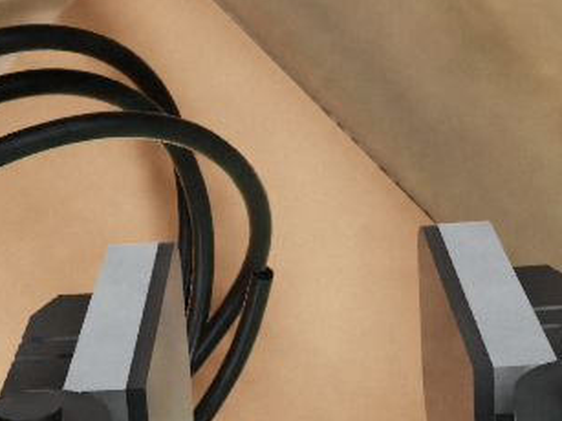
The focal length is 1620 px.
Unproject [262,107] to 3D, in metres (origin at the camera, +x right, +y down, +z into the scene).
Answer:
(-0.003, -0.019, 0.297)

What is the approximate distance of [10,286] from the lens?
29.4 cm

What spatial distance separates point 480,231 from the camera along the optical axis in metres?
0.155

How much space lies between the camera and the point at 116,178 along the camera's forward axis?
11.63 inches

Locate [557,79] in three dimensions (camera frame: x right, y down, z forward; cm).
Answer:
(3.0, -1.4, 17.7)

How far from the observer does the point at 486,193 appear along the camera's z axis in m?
0.237

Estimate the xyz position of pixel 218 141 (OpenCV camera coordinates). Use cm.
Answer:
(-0.9, -1.0, 24.2)

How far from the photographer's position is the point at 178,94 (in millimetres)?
296

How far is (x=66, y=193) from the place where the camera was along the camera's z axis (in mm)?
295

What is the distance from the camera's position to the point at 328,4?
22.6cm

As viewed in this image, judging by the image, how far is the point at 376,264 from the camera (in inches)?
11.73

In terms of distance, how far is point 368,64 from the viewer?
0.235 meters
